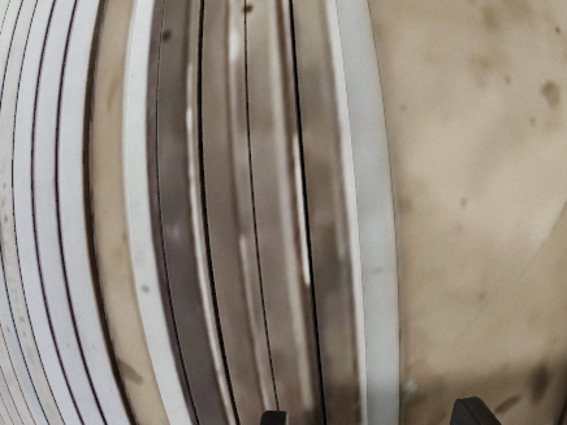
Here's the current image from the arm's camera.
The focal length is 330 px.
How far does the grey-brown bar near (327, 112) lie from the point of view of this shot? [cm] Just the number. 14.2
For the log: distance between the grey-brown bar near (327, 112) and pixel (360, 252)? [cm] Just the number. 6.5
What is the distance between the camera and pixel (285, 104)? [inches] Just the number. 5.6
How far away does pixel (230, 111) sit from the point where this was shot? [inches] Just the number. 5.8
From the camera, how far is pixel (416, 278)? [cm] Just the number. 14.9
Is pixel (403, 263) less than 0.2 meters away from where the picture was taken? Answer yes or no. yes
